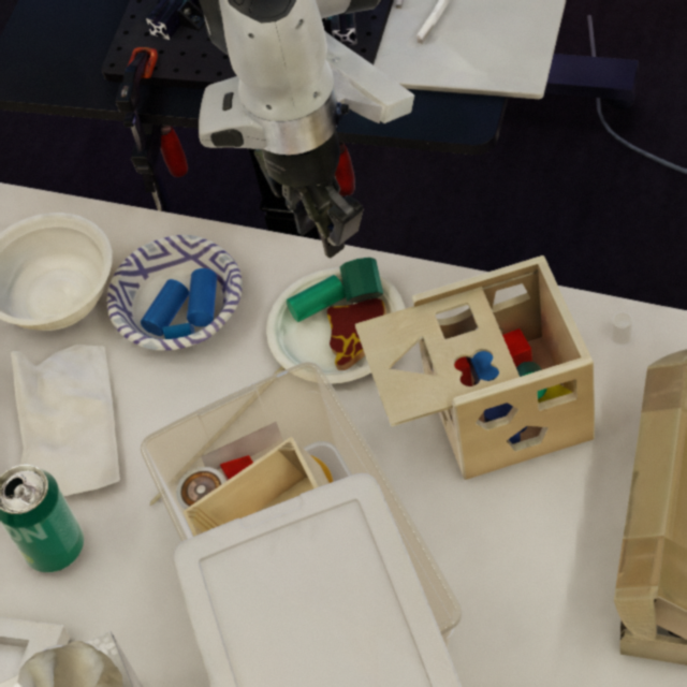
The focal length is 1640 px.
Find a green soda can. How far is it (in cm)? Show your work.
Position in the image: (26, 505)
Opposite edges: (7, 534), (67, 502)
Size in the image = sqrt((67 - 7)^2 + (534 - 502)^2) = 68 px
True size ≈ 6.5 cm
Depth = focal length * true size / size in the image = 1640 * 6.5 / 68 = 156.8 cm
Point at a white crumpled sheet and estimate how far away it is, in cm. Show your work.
Position in the image: (75, 428)
Opposite edges: (20, 425), (113, 416)
Size in the image = sqrt((113 - 20)^2 + (425 - 416)^2) = 93 px
True size ≈ 10.0 cm
Depth = focal length * true size / size in the image = 1640 * 10.0 / 93 = 176.3 cm
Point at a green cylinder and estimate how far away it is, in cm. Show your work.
Position in the image: (305, 309)
Opposite edges: (289, 312), (342, 284)
Size in the image = sqrt((342 - 289)^2 + (312 - 284)^2) = 60 px
True size ≈ 6.4 cm
Depth = focal length * true size / size in the image = 1640 * 6.4 / 60 = 174.9 cm
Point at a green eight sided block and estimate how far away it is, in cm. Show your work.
Position in the image: (369, 281)
Opposite edges: (356, 258), (365, 300)
Size in the image = sqrt((365 - 356)^2 + (300 - 258)^2) = 43 px
True size ≈ 4.7 cm
Depth = focal length * true size / size in the image = 1640 * 4.7 / 43 = 179.3 cm
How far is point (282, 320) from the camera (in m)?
1.780
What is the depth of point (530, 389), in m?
1.548
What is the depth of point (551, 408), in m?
1.586
